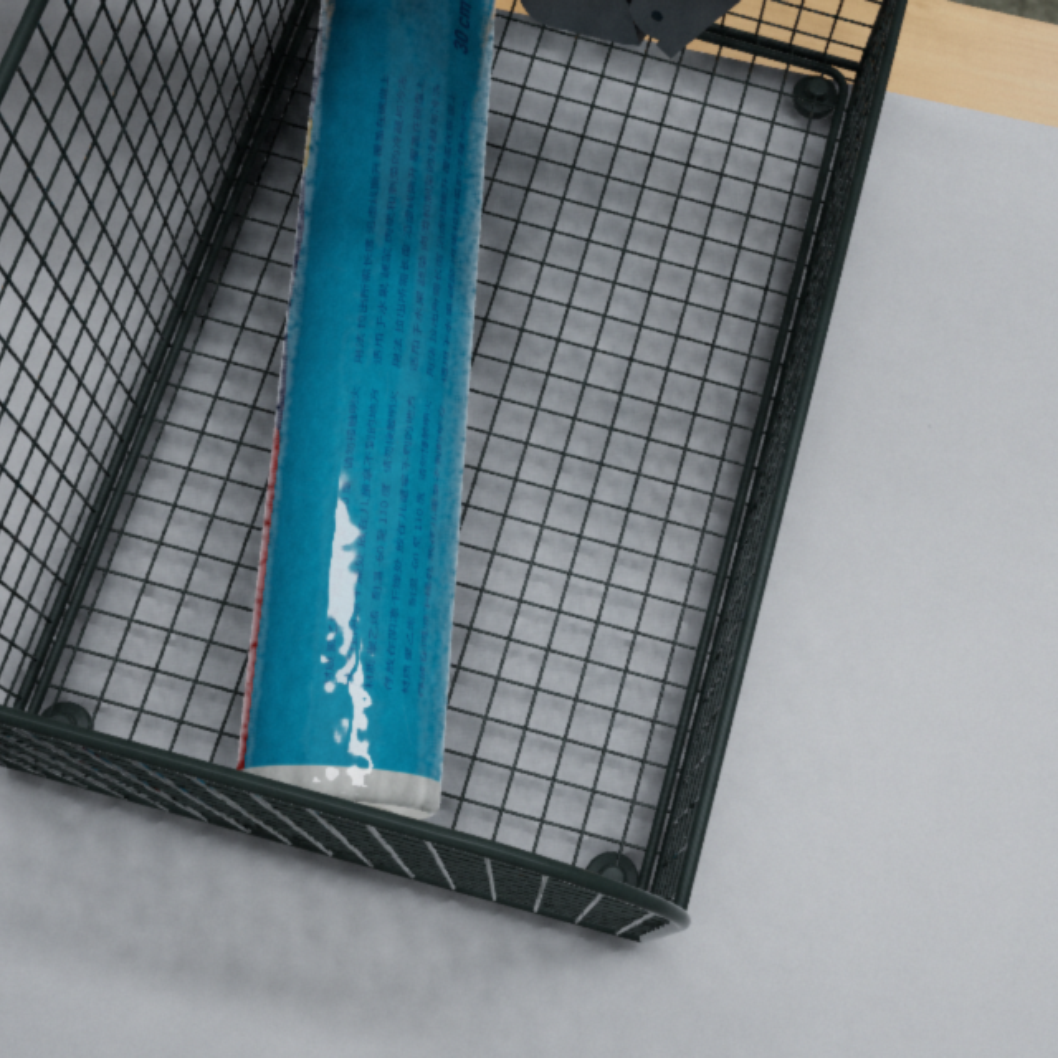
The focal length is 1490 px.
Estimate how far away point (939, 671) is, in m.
0.487
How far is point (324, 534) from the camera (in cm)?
41.6
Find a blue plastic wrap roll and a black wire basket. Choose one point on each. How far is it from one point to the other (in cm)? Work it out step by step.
Blue plastic wrap roll: pixel (374, 546), depth ≈ 41.6 cm
Black wire basket: pixel (40, 741), depth ≈ 32.3 cm
Difference across the image ≈ 7.0 cm
Depth difference = 41.6 - 32.3 = 9.3 cm
Total distance = √(difference across the image² + depth difference²) = √(7.0² + 9.3²) = 11.6 cm
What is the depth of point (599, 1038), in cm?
44.5
